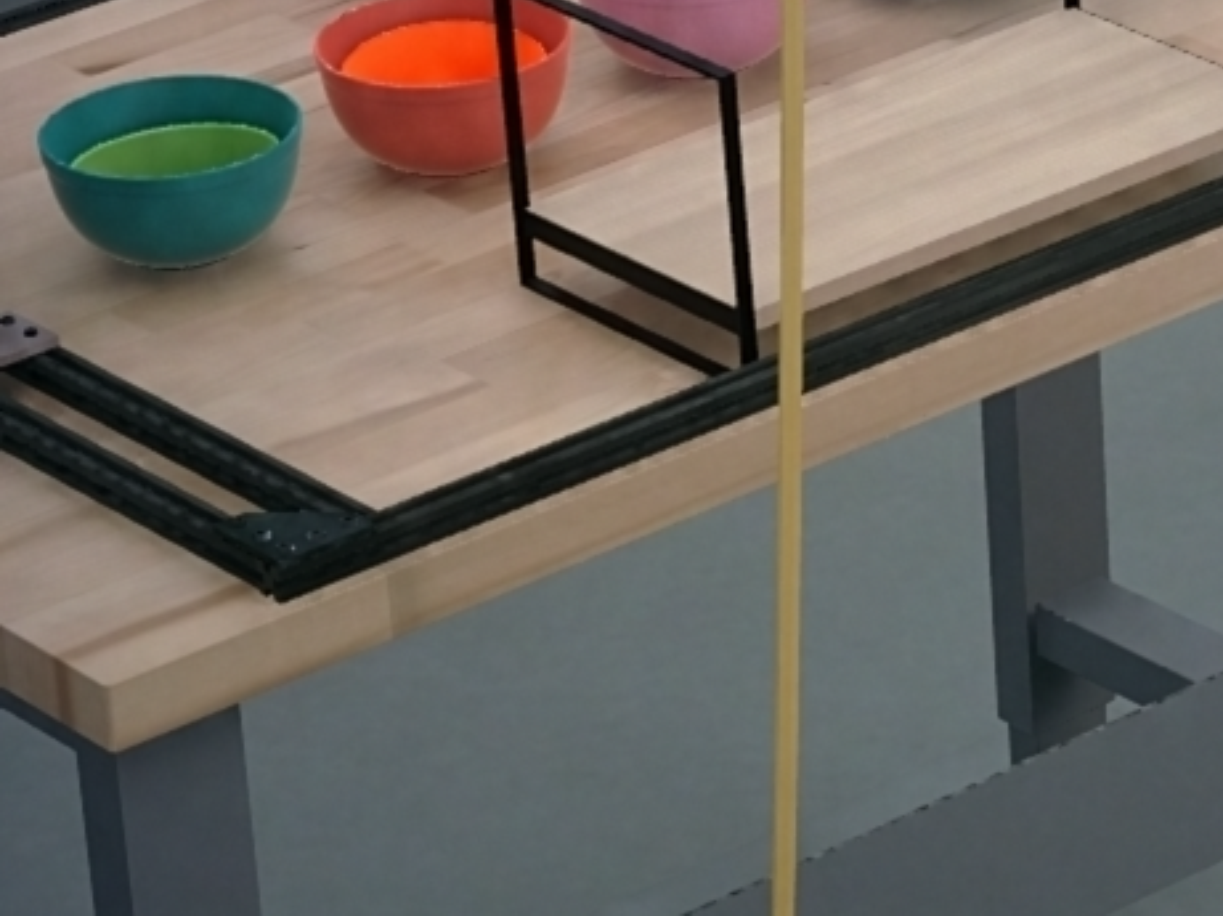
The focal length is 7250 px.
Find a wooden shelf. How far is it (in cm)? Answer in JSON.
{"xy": [1073, 126], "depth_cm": 402.5}
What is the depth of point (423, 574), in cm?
367.9
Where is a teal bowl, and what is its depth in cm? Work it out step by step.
Location: (245, 211)
Endpoints: (47, 172), (296, 172)
Size in the image = 296 − 47 = 249 px
True size ≈ 13.6 cm
Distance = focal length × true size / size in the image = 7250 × 13.6 / 249 = 396.0 cm
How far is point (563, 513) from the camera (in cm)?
373.0
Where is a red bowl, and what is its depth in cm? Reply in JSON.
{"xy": [457, 134], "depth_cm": 406.3}
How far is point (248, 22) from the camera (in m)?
4.340
